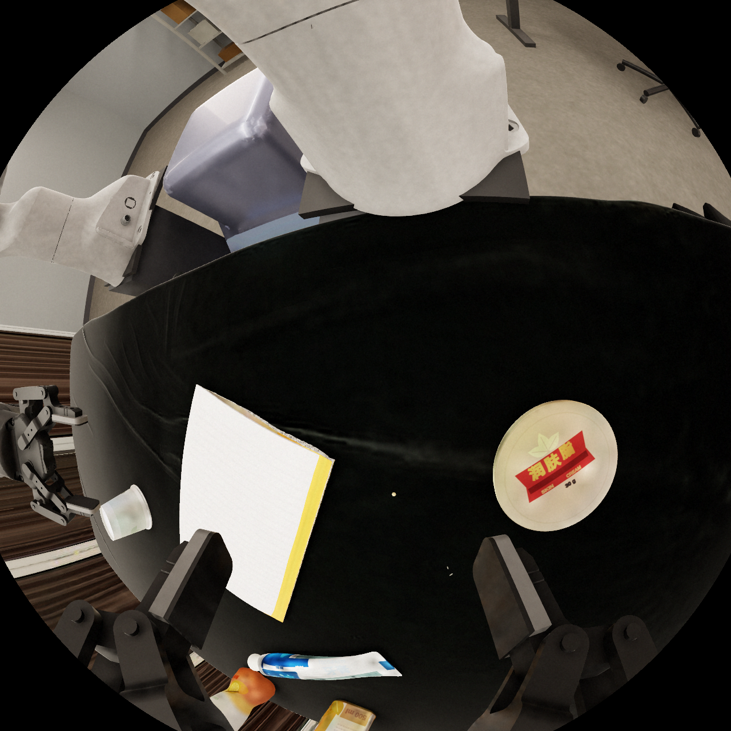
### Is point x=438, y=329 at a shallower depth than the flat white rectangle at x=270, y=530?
yes

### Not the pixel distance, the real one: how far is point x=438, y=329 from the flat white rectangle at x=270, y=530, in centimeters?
roughly 19.8 cm

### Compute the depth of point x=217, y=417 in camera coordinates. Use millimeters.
roughly 211 mm

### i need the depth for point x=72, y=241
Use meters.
roughly 0.225 m

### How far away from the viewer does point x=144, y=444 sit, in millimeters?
roughly 288 mm

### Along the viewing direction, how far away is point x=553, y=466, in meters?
roughly 0.125 m

